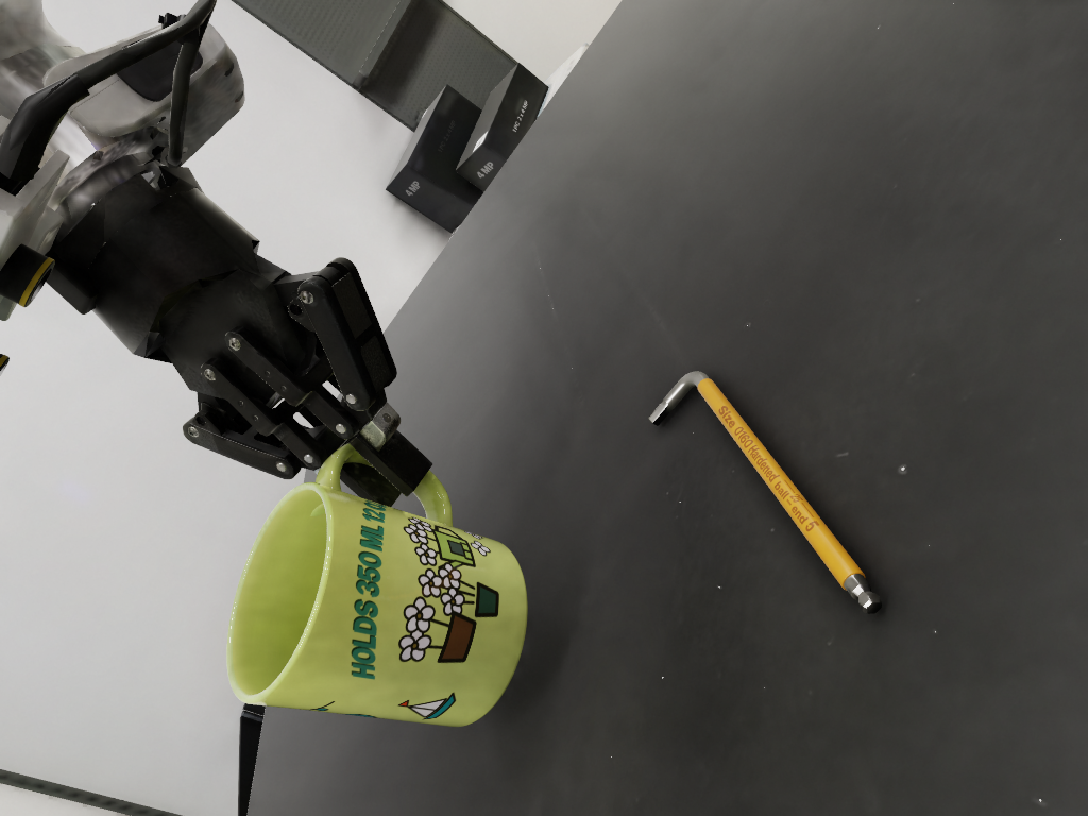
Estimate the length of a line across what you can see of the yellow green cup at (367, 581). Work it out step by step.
Real size ≈ 12.4 cm
Endpoints: (243, 567), (526, 599)
Apparent size = √((526 − 243)² + (599 − 567)²) = 285 px
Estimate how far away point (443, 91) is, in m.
1.39
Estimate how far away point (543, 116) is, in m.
0.83
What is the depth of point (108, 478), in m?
1.07
